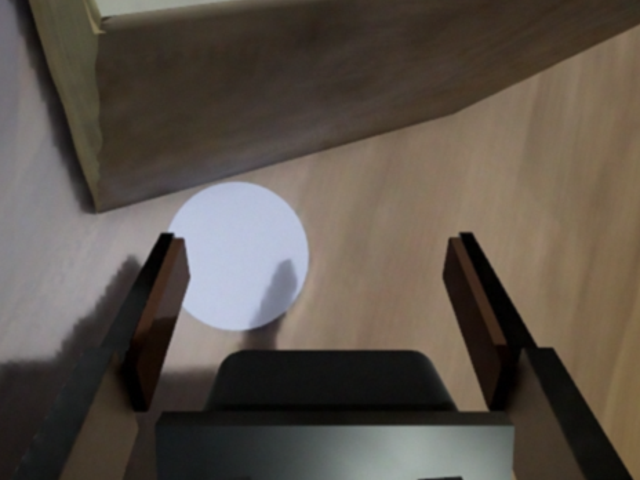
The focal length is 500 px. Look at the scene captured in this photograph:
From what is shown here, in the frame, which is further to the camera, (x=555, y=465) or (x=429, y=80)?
(x=429, y=80)

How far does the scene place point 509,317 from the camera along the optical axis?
11.6cm

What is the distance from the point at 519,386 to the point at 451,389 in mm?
216

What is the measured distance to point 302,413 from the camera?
0.133 feet

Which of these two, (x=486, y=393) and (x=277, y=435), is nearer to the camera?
(x=277, y=435)

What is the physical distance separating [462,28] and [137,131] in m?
0.08

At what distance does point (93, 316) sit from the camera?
23.3 centimetres

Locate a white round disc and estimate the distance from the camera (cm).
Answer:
[251,253], 26.4 cm

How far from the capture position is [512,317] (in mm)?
116

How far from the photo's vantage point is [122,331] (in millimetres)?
111

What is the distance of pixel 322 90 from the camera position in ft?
0.45

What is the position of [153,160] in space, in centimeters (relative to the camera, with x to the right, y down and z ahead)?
(-5.3, -2.5, 15.7)

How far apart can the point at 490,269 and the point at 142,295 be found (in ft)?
0.28

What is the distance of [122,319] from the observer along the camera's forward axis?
11.4cm

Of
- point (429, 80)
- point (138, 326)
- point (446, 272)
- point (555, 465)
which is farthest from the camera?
point (429, 80)

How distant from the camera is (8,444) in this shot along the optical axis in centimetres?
21.7

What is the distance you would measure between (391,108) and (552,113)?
20.9 centimetres

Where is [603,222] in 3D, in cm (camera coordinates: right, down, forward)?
(20.8, -1.3, 37.4)
